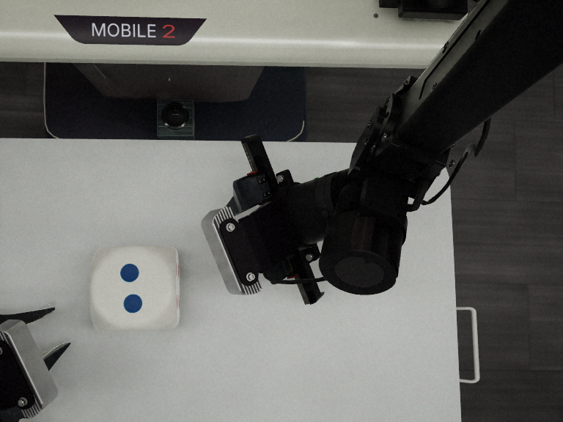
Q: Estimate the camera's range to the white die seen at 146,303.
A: 23.4 inches
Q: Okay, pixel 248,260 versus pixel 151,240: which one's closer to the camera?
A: pixel 248,260
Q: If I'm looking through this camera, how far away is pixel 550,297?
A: 55.7 inches
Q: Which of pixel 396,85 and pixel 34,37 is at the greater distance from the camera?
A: pixel 396,85
